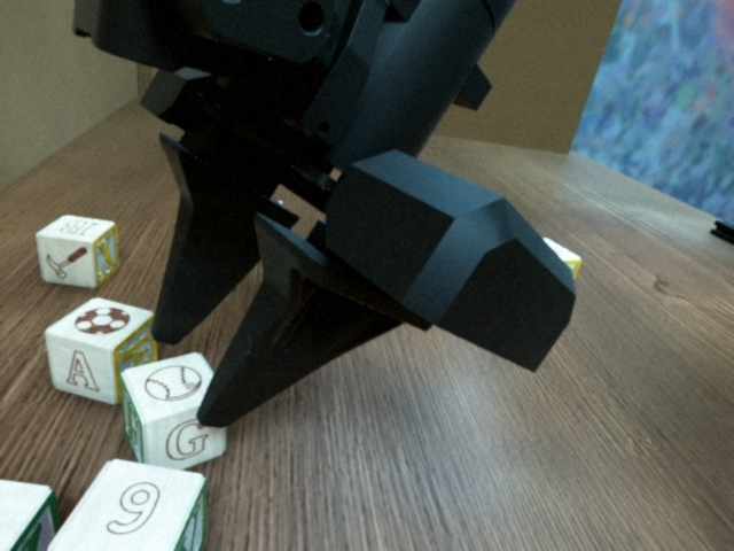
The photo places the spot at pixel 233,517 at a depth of 0.167m.
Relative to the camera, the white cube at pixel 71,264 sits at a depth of 0.268m.
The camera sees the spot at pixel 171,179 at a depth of 0.456m.
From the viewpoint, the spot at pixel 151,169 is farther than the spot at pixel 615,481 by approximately 0.262m.
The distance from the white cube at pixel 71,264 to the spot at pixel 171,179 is 0.207m.
